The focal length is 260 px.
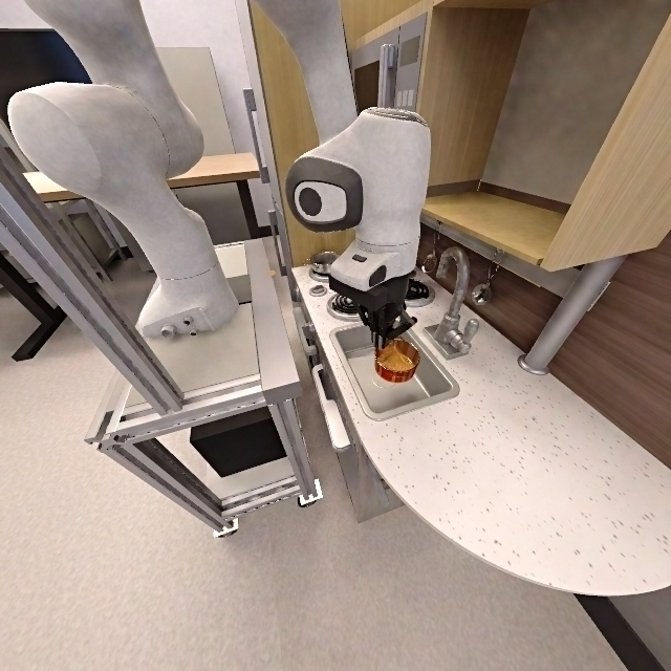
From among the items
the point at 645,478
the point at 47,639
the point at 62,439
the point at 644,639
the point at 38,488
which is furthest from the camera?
the point at 62,439

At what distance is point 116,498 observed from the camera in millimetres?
846

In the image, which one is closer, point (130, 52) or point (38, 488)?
point (130, 52)

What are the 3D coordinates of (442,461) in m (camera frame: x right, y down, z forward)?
(0.156, 0.183, 0.371)

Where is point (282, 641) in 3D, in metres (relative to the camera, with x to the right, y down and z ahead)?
(-0.124, 0.718, 0.601)

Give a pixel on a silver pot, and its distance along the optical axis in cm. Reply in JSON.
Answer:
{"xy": [326, 258], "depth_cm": 83.3}

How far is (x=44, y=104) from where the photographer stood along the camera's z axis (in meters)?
0.255

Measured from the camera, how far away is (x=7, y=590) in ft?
2.260

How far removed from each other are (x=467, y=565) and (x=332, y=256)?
37.48 inches

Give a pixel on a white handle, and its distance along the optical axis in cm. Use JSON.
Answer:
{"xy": [331, 415], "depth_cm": 58.0}

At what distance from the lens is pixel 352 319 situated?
62.0 centimetres

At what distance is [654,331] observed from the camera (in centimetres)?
33.3

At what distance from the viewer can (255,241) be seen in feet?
2.822

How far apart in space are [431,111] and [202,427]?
759 millimetres

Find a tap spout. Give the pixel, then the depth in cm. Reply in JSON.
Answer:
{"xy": [456, 306], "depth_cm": 48.2}

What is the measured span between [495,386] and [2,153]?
0.644 meters

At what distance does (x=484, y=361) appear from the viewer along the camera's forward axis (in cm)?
51.1

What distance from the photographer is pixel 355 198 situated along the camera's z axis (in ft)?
0.975

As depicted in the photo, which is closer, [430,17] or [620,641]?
[430,17]

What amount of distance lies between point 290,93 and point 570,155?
0.577 metres
